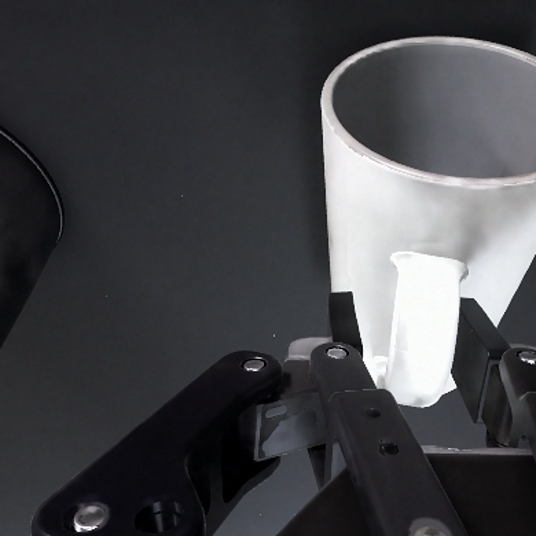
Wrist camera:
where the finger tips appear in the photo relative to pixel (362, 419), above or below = above
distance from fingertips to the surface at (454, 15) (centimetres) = 11.1
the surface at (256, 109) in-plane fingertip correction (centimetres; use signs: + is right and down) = [-4.8, -5.9]
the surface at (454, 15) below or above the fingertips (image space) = above
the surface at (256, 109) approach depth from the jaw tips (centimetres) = 7.6
